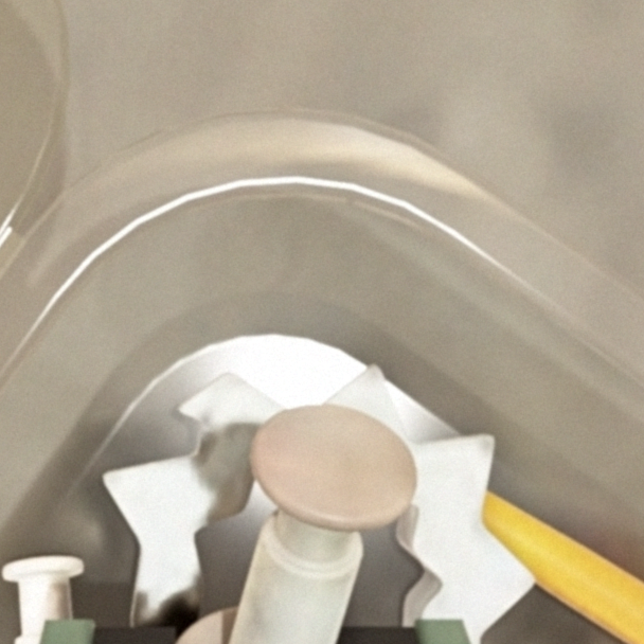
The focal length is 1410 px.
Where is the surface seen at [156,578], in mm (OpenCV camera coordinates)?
(-20, 31, 167)

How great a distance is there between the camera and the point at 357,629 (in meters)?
0.13

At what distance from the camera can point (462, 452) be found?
17.5cm

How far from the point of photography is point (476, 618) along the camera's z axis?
0.18 meters

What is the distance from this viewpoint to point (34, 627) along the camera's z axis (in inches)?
6.68

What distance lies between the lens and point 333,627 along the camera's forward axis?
0.399 ft

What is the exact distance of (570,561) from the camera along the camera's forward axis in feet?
0.59

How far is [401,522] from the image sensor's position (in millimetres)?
180

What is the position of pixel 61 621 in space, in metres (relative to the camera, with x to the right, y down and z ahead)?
(-0.024, 0.027, 0.126)

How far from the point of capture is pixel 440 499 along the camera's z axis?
0.17 m

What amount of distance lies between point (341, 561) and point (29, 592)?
6.7 cm
